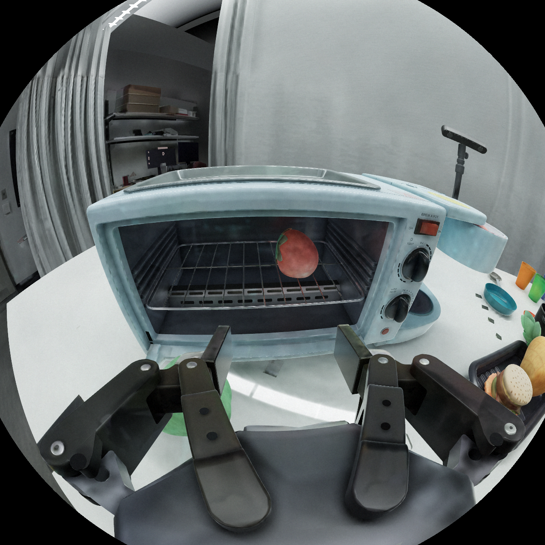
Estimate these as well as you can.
### How wide is the red strawberry plushie located at (294, 259), for grasping purposes? Reply in plain English.
My estimate is 51 millimeters.

### distance the red strawberry plushie located at (294, 259) and the gray metal tray located at (213, 173)
Reply in plain English.
Just about 159 millimeters.

